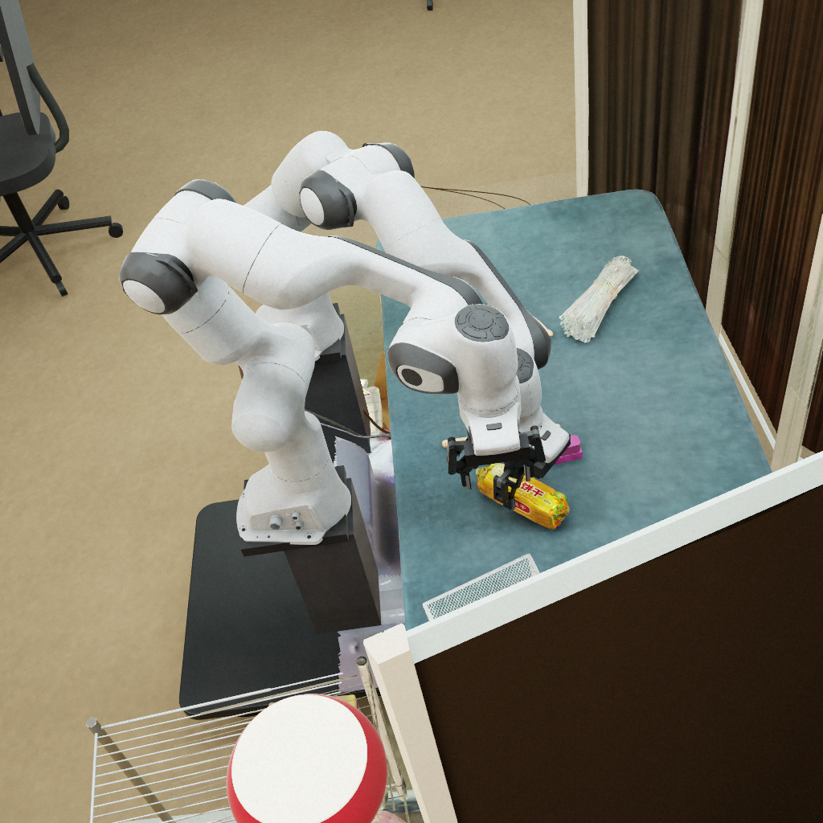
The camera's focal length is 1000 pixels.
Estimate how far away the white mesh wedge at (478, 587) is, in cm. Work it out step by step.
True span ≈ 20.0 cm
Endpoints: (425, 610), (534, 563)
Apparent span = √((534 - 425)² + (610 - 563)²) = 119 px
Distance from the camera = focal length × true span / apparent span = 1000 × 20.0 / 119 = 168.1 cm
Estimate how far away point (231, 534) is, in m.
2.639
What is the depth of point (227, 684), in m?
2.339
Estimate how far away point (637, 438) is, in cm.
195.5
